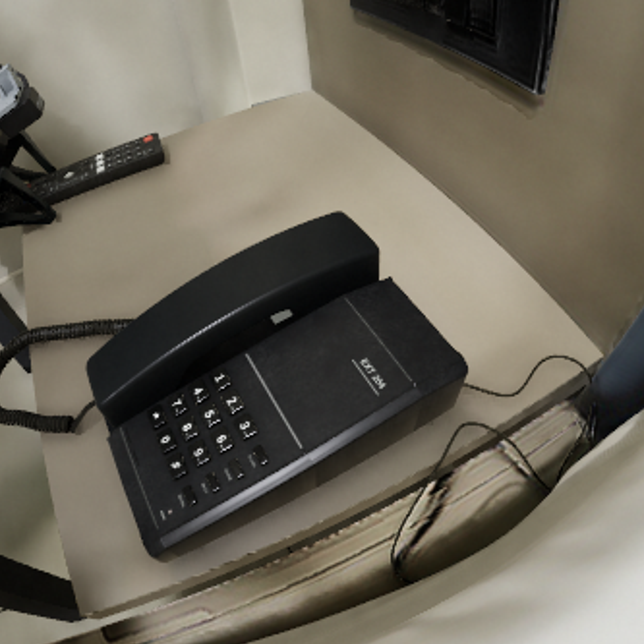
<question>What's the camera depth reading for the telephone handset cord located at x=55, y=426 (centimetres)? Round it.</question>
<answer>28 centimetres.</answer>
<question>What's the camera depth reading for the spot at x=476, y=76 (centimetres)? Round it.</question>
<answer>31 centimetres.</answer>
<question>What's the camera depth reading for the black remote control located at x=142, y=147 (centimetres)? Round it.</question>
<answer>47 centimetres.</answer>
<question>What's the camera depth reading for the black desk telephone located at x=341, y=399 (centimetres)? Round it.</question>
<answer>24 centimetres.</answer>
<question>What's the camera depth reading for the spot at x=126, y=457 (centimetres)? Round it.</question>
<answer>25 centimetres.</answer>
